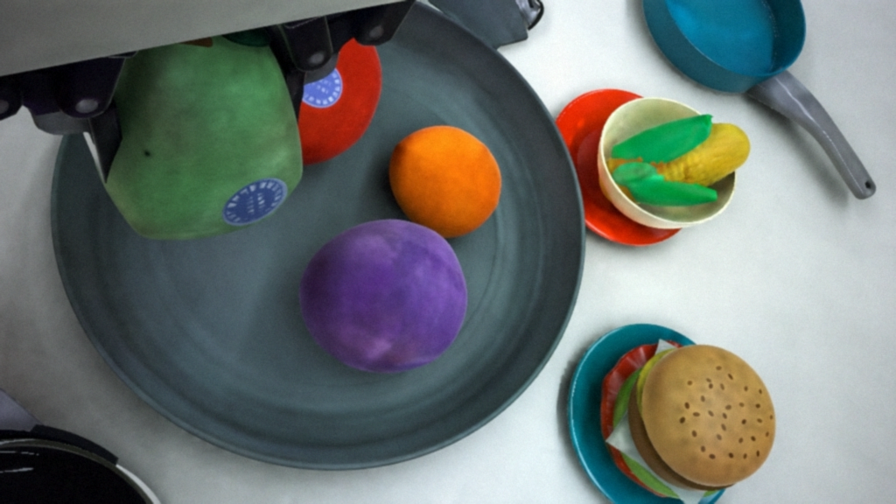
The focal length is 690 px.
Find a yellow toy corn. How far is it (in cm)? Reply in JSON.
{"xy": [640, 164], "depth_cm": 37.5}
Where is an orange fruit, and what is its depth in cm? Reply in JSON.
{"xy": [448, 187], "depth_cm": 32.6}
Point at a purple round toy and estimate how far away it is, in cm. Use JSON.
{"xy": [365, 282], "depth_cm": 26.8}
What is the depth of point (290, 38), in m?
0.18
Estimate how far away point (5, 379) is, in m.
0.30
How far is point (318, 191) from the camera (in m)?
0.36
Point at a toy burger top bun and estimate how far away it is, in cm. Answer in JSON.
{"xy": [724, 444], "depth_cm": 30.5}
